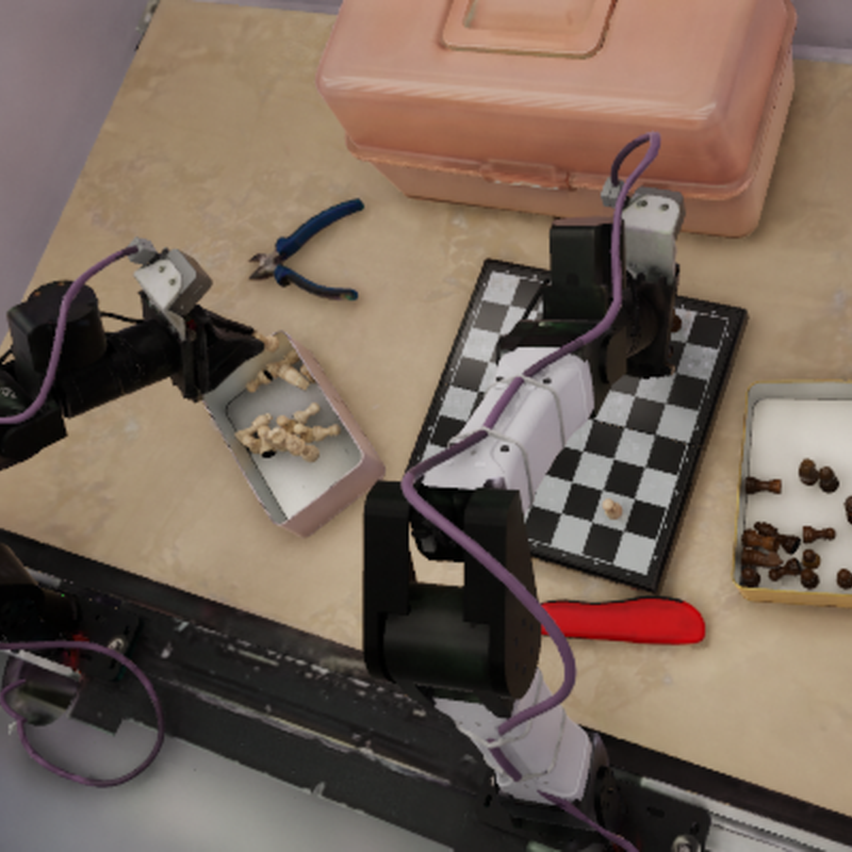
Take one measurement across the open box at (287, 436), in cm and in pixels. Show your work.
Real size ~ 12.5 cm
Edges: (239, 468), (342, 401)
Size in pixels = sqrt((342 - 239)**2 + (468 - 401)**2) = 123 px
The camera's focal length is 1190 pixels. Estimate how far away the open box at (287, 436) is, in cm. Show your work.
Depth = focal length * real size / size in pixels = 1190 * 12.5 / 123 = 120.9 cm
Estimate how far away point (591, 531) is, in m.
1.101
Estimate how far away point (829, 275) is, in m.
1.130
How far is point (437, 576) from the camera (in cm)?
115.4
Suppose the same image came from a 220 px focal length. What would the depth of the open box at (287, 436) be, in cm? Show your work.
Depth = focal length * real size / size in pixels = 220 * 12.5 / 123 = 22.4 cm
